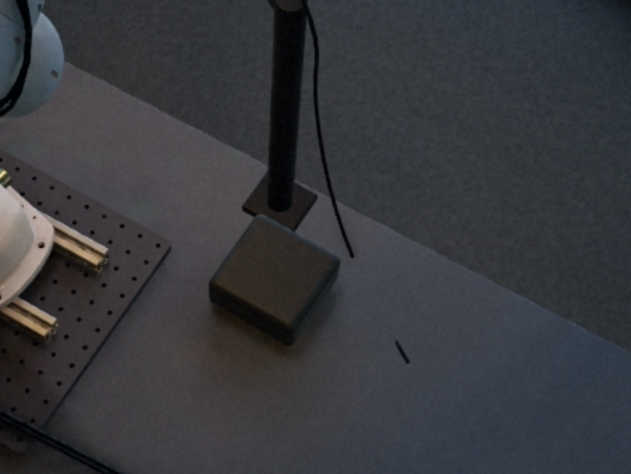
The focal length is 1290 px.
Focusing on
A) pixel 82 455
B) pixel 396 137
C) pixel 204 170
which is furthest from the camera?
pixel 396 137

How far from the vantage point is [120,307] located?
4.829 ft

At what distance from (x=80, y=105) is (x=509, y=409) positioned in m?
0.647

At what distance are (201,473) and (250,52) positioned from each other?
4.903 ft

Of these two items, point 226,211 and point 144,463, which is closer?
point 144,463

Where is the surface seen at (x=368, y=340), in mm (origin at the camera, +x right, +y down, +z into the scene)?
(61, 119, 1484)

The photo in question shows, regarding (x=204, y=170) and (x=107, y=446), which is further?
(x=204, y=170)

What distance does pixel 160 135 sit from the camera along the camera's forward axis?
63.00 inches

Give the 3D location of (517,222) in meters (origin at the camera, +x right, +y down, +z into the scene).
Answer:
(0.402, -0.029, 2.590)

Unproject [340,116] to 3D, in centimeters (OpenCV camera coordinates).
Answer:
(5.2, -25.0, 268.1)

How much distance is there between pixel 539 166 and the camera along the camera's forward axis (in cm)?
265.3

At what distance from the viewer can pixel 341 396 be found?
4.756ft

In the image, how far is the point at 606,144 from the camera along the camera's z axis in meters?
2.687

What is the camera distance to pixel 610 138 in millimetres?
2694

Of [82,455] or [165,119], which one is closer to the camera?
[82,455]

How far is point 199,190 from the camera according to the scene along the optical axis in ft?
5.138

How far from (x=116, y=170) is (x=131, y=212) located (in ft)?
0.205

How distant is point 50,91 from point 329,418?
1.885ft

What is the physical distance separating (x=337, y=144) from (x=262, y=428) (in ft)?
4.240

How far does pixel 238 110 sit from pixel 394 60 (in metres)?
0.356

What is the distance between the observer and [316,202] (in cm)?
156.7

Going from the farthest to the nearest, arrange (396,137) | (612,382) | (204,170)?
(396,137), (204,170), (612,382)

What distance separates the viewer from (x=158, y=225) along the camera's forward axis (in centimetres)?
154.0
